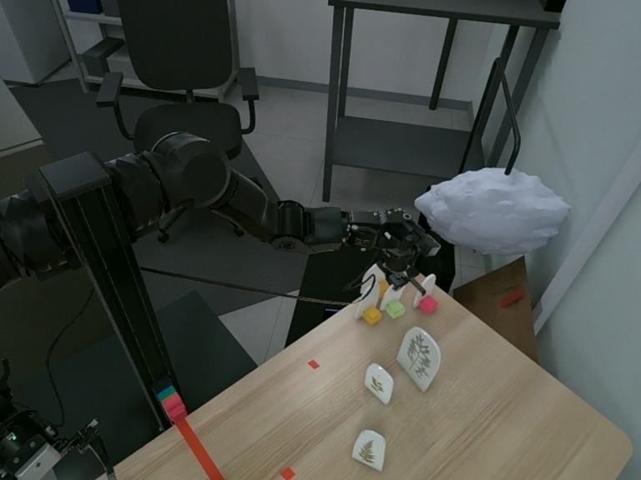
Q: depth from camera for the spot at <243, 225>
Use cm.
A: Looks like 75.9cm.
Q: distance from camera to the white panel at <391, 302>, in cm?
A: It's 104.8cm away.
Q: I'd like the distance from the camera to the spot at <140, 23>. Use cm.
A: Looks like 199.0cm.
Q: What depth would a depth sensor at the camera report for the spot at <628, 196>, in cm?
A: Somewhere near 109.2cm.
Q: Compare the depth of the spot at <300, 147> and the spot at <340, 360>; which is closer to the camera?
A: The spot at <340, 360> is closer.
